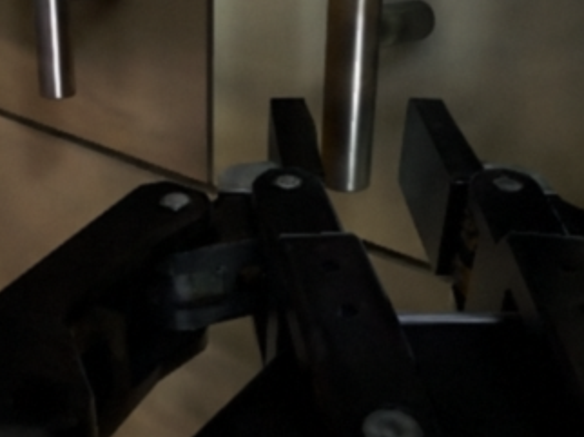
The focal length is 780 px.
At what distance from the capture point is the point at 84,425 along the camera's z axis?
83 mm

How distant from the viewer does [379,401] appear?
3.18 inches

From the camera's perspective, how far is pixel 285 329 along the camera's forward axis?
108 mm

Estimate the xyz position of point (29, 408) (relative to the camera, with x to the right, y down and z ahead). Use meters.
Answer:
(-0.029, 0.021, 0.087)

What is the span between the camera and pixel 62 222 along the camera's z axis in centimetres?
32.8

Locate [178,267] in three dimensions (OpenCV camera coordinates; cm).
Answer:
(-1.8, 0.7, 12.0)

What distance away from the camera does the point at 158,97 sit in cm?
26.4

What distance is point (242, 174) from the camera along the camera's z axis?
0.140 m

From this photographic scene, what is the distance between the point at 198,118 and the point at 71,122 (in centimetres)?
7.5

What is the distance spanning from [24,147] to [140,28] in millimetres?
103

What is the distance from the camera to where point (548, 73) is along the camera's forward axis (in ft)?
0.574

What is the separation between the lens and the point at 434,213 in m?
0.150

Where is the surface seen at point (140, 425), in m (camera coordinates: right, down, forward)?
(-0.064, 0.085, 0.330)

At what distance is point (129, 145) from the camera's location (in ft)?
0.926
